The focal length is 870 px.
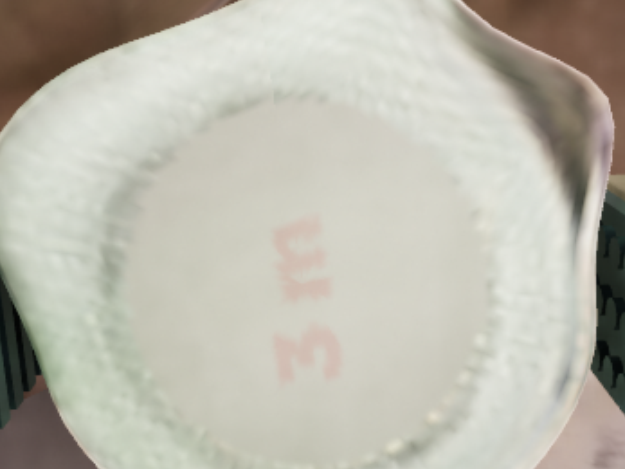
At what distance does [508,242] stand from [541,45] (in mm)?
71

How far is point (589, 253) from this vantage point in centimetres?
7.5

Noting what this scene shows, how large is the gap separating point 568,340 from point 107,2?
5.5 centimetres

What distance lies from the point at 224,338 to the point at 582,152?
3.5 centimetres

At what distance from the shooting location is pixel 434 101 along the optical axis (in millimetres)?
74

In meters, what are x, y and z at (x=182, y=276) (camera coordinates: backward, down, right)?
(-0.078, 0.004, -0.011)

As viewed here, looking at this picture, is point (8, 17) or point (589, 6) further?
point (589, 6)

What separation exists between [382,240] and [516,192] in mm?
12

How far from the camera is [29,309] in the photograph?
80 millimetres

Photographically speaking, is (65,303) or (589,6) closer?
(65,303)

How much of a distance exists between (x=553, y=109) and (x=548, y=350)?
0.81 inches

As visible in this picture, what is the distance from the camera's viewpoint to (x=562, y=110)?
0.073m

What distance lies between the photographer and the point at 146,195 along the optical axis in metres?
0.077

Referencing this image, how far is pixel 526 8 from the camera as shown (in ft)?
0.428

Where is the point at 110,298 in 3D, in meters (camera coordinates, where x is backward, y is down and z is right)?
(-0.079, 0.006, -0.018)

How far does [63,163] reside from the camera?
0.079m

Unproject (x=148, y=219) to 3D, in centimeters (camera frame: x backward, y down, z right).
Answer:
(-7.8, -0.1, -1.5)

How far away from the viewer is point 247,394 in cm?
7.8

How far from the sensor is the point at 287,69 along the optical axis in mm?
75
